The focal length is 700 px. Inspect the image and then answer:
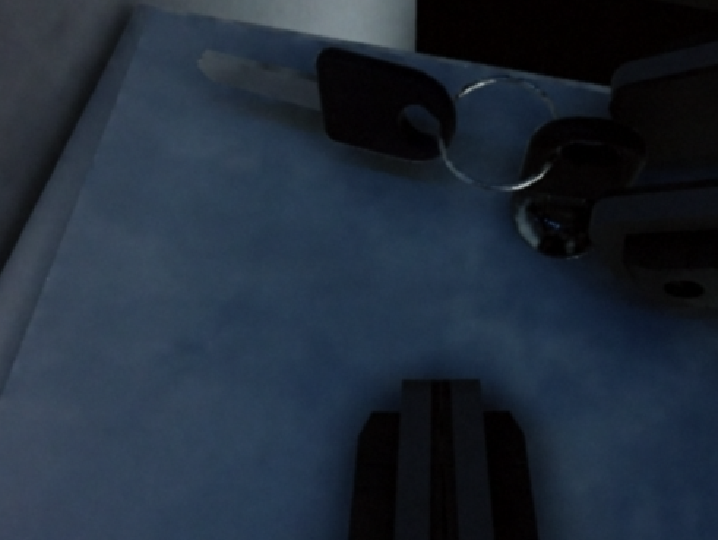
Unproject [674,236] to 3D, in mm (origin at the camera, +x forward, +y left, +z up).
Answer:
(109, -51, 5)

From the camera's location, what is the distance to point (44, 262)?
17.7 cm

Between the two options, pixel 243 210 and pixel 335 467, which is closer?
pixel 335 467

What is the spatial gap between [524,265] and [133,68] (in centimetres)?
10.0

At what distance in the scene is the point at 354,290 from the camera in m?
0.147

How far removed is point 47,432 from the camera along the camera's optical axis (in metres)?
0.145

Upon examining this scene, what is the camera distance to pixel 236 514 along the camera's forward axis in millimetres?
135

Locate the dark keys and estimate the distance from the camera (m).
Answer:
(571, 176), 0.128 m

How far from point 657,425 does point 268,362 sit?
0.078 m

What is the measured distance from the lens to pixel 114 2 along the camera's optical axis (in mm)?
206

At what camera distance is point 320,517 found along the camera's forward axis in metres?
0.133

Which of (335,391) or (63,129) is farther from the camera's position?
(63,129)

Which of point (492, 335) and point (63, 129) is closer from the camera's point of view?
point (492, 335)

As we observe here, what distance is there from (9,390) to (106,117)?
79mm

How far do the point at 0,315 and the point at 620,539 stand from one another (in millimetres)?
145

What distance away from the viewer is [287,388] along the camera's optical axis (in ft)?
0.467

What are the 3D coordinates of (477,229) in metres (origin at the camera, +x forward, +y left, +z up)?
(0.149, -0.025, 0.009)

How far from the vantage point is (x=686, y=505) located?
126 millimetres
